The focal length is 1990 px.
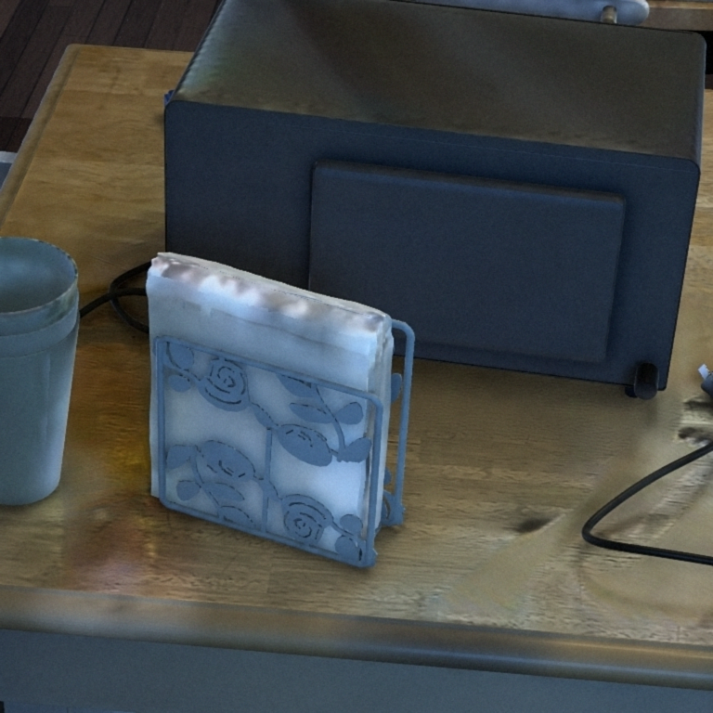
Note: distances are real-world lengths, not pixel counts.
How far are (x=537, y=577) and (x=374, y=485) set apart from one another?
5.00 inches

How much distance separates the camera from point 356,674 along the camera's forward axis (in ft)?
4.15

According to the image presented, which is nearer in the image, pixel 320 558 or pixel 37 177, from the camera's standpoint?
pixel 320 558

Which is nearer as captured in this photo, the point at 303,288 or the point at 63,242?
the point at 303,288

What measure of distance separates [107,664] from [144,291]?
0.32 meters

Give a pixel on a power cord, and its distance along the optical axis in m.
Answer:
[94, 304], 1.469 m

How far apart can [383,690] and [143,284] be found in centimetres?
40.9

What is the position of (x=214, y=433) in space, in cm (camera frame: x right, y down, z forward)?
(-8.9, 4.8, 125.0)

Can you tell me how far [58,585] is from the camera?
1.23 metres

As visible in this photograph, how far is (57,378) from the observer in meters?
1.24

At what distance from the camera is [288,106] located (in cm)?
132.8

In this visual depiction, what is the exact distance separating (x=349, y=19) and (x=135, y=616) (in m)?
0.48

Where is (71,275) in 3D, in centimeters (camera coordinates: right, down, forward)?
(-17.9, -5.1, 124.3)

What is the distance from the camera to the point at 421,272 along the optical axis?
1.36 metres

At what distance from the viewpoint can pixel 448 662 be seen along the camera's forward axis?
1.21 meters

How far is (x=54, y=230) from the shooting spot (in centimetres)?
158.1

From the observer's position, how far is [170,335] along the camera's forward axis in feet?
4.00

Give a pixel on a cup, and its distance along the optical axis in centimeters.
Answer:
[19, 348], 120.4 centimeters

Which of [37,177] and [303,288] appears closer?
[303,288]
